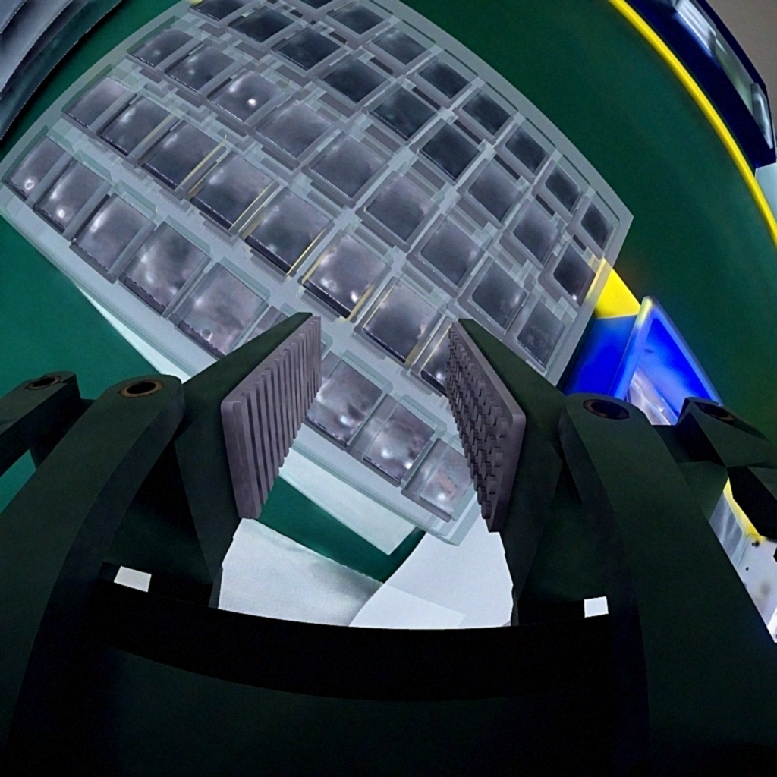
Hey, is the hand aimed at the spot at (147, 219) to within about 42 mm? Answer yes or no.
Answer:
no
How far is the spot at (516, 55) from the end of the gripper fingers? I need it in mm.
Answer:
287 mm
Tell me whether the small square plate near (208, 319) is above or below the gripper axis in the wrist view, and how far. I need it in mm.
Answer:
up: 9 mm
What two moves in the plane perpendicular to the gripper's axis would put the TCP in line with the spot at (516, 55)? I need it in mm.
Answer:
right: 97 mm; up: 194 mm
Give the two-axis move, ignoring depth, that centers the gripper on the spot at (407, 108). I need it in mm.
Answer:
right: 9 mm; up: 99 mm
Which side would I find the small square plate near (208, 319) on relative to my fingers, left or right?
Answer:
left
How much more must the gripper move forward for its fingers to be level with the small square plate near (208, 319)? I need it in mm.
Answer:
17 mm
